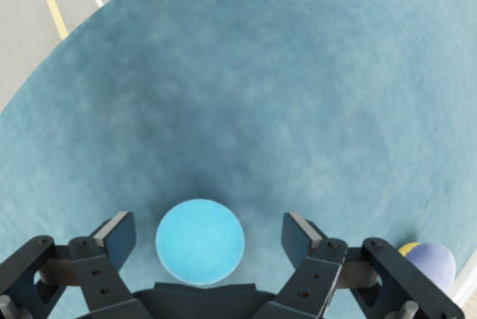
Operator: left or right of the jaws: the surface at (73, 36)
Robot: left
Operator: Tell me how to nudge the arm so it's aiming right at the surface at (28, 176). Give it in inches. Round it.
Robot: 6 to the left, then 1 up
Operator: left or right for the surface at (229, 161)
Robot: right
Operator: Wrist camera view: which way, up or down, to aim the gripper at the surface at (73, 36)?
Robot: up
